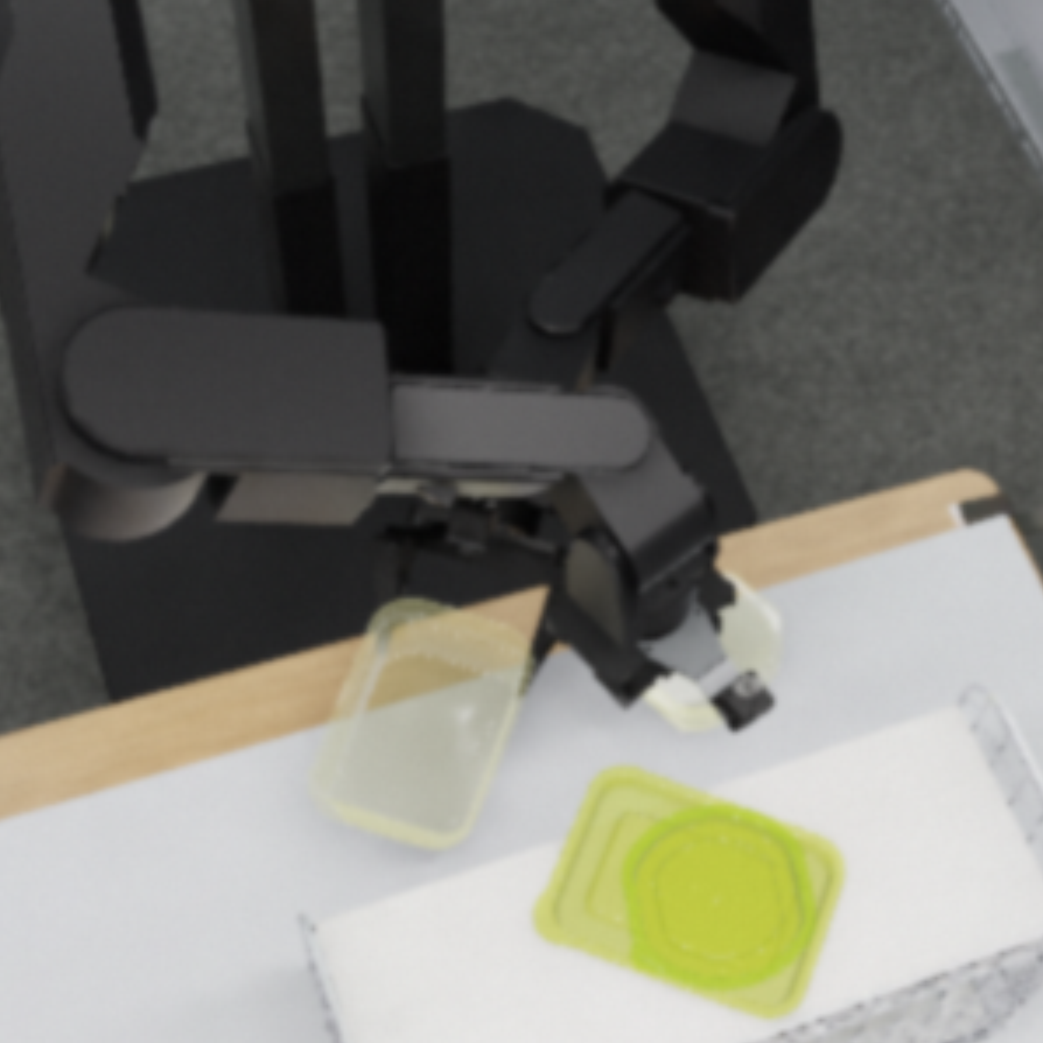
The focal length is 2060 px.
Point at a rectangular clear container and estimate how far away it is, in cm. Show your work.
Pixel: (442, 691)
Opposite edges: (341, 693), (503, 753)
Size in the image = √((503 − 341)² + (753 − 693)²) = 173 px
True size ≈ 11.0 cm
Depth = focal length × true size ÷ size in the image = 2060 × 11.0 ÷ 173 = 131.0 cm
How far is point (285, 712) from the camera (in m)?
1.39
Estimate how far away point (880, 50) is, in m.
2.52
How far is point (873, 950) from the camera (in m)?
1.11
